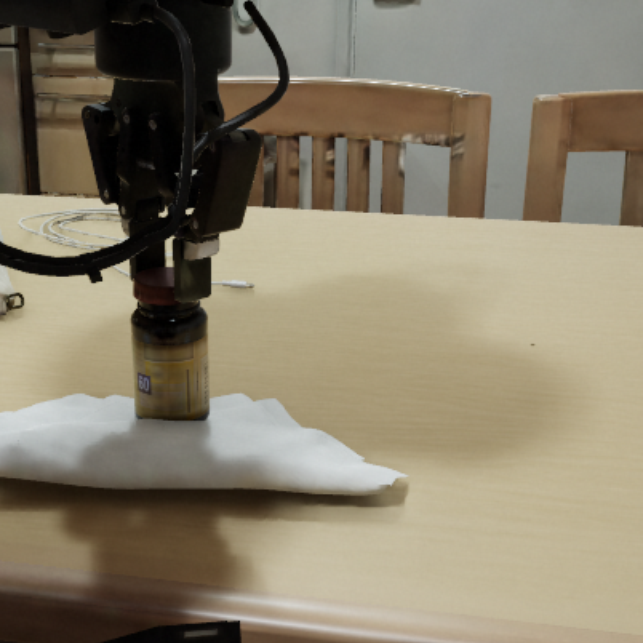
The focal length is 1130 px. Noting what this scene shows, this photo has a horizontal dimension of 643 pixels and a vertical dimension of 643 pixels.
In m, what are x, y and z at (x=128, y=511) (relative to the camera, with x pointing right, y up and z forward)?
(-0.103, -0.102, 0.600)

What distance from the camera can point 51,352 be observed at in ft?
2.667

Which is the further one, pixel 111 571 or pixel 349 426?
pixel 349 426

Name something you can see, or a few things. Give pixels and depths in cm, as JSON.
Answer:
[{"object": "dark pill bottle", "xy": [167, 371], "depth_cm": 65.0}, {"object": "white paper towel", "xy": [0, 440], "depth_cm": 61.1}, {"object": "white coiled cable", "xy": [103, 210], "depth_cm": 116.8}, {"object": "dark red bottle cap", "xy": [151, 290], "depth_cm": 63.6}]

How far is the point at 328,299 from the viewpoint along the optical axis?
3.080 feet

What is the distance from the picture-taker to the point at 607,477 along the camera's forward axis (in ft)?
2.140

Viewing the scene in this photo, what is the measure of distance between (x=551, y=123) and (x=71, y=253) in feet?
1.999

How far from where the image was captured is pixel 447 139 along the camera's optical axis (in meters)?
1.364

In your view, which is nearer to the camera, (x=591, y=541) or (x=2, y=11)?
(x=2, y=11)

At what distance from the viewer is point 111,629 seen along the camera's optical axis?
1.734ft

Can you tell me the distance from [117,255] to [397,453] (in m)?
0.251

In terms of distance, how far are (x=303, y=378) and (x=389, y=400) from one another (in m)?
0.067

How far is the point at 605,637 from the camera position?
1.666 feet

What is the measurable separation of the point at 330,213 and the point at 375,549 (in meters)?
0.680

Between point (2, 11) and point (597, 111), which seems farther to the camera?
point (597, 111)

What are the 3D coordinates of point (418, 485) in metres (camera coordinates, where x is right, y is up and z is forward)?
(0.054, -0.092, 0.637)

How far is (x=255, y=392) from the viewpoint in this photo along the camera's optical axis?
2.472 feet

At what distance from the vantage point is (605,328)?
0.887 meters
